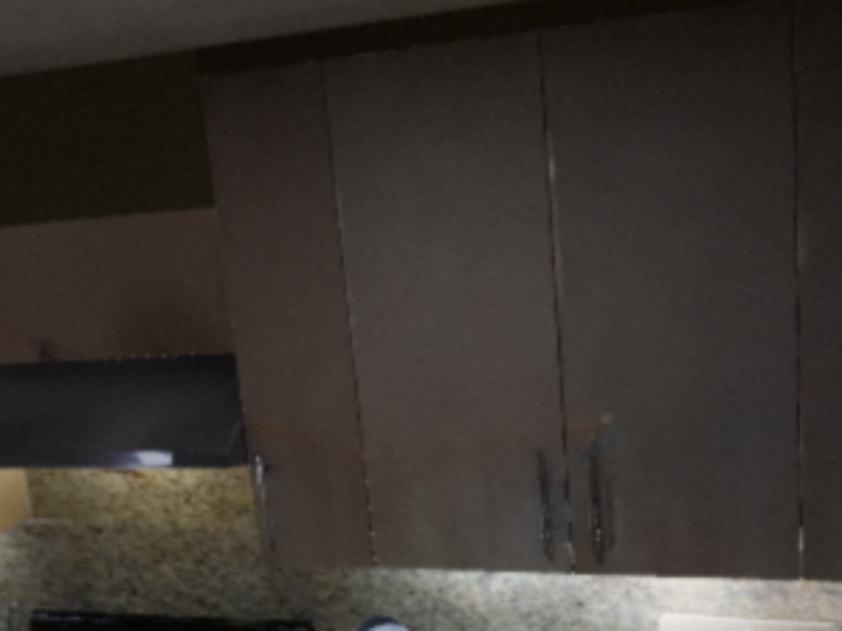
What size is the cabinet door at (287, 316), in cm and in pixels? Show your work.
Physical size ≈ 99.2 cm
Edge pixels: (260, 70), (315, 568)
Apparent size = √((315 − 260)² + (568 − 70)²) = 501 px
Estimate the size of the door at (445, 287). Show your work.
Physical size ≈ 99.2 cm
Edge pixels: (430, 45), (464, 571)
Apparent size = √((464 − 430)² + (571 − 45)²) = 527 px
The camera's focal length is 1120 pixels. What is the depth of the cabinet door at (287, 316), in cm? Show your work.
Distance = focal length × physical size / apparent size = 1120 × 99.2 / 501 = 221.8 cm
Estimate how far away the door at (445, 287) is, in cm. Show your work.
Distance = focal length × physical size / apparent size = 1120 × 99.2 / 527 = 210.8 cm
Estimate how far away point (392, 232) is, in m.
2.085
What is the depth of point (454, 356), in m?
2.105
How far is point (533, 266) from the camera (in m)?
2.013
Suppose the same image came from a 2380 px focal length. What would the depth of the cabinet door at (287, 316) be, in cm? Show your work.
Distance = focal length × physical size / apparent size = 2380 × 99.2 / 501 = 471.2 cm
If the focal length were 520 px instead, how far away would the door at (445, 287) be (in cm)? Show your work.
Distance = focal length × physical size / apparent size = 520 × 99.2 / 527 = 97.9 cm
